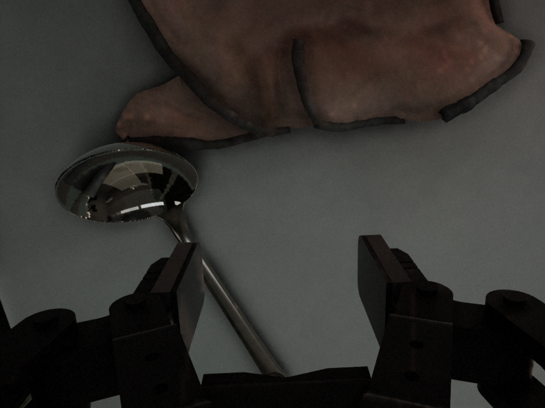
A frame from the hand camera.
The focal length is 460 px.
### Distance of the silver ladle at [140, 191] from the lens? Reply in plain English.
The silver ladle at [140, 191] has a depth from the camera of 0.271 metres.

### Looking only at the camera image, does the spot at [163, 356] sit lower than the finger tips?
Yes.

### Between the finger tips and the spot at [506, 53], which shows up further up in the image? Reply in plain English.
The spot at [506, 53] is further up in the image.

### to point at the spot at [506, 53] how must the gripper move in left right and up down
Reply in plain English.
The gripper is lined up with the spot at [506, 53] once it moves 0.117 metres to the right and 0.070 metres up.

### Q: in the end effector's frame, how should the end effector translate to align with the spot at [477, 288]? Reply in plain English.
To line the gripper up with the spot at [477, 288], it should move 0.129 metres to the right and 0.076 metres down.

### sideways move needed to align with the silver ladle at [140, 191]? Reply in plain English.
Compared with the fingertips, the silver ladle at [140, 191] sits off to the side by 0.080 metres to the left.

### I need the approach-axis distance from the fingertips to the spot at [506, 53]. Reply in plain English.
Counting only the direction the gripper points, the spot at [506, 53] is ahead of the jaw tips by 0.102 metres.

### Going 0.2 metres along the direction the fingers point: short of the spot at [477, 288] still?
No.

